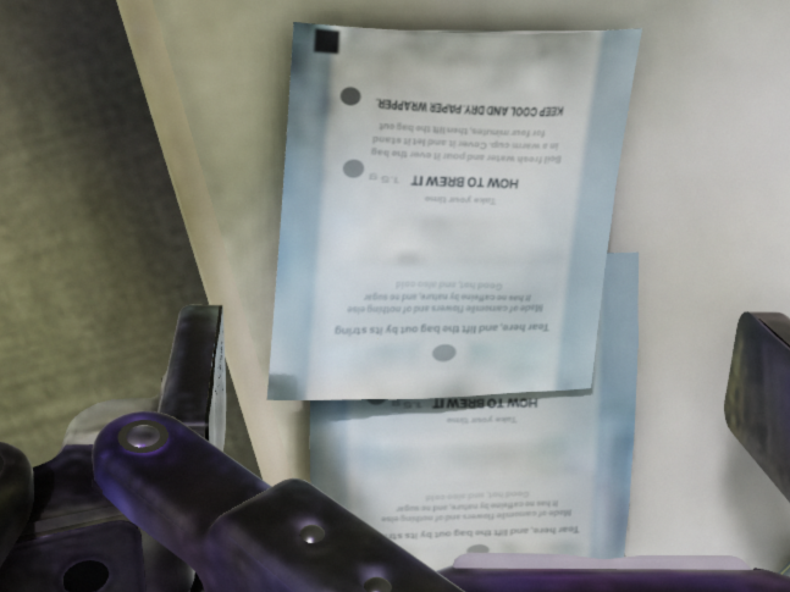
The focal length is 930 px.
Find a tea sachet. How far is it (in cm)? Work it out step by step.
Position in the image: (493, 180)
Opposite edges: (441, 397), (467, 30)
Span in pixels = √((467 − 441)² + (397 − 30)²) = 368 px
Physical span ≈ 7.2 cm
Depth = focal length × physical span ÷ span in pixels = 930 × 7.2 ÷ 368 = 18.2 cm
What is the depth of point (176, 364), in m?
0.132
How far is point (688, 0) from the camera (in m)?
0.175
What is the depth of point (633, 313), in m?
0.190
